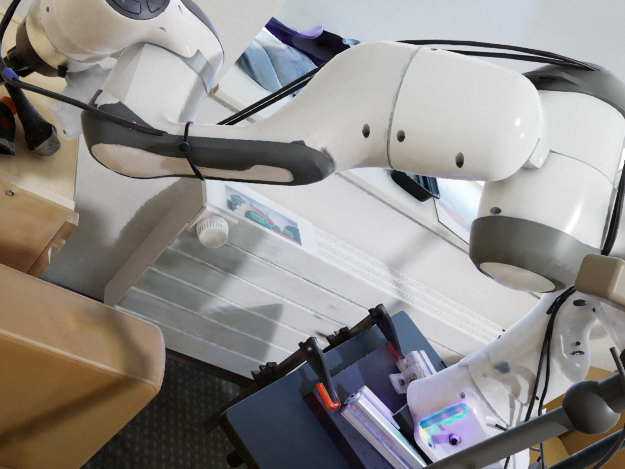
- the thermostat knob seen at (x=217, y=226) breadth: 0.06 meters
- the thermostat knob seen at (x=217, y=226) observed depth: 1.40 meters
